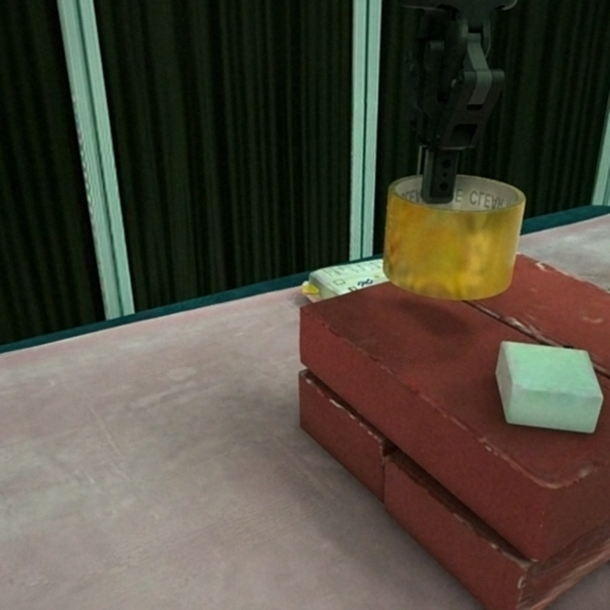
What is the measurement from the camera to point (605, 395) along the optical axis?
15.20 inches

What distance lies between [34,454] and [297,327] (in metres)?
0.30

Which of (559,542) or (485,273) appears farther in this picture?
(485,273)

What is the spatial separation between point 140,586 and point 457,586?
7.67 inches

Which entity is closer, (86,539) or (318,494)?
(86,539)

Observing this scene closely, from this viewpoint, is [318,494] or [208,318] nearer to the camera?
[318,494]

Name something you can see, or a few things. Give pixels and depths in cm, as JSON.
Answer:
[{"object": "small white block", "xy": [549, 403], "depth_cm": 34.8}]

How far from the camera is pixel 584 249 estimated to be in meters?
0.92

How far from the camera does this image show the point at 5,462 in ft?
1.65

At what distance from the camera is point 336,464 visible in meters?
0.49

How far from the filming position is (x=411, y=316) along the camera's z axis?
1.557 ft

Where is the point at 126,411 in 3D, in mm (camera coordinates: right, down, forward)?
(-160, 95, 564)

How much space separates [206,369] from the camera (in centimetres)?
62.8

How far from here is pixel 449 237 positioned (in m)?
0.38

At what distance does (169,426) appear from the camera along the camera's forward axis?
1.780ft

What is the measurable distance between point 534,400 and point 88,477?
0.33 meters

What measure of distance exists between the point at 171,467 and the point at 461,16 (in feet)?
1.23

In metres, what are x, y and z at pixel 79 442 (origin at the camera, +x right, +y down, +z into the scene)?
(-0.187, 0.114, 0.524)
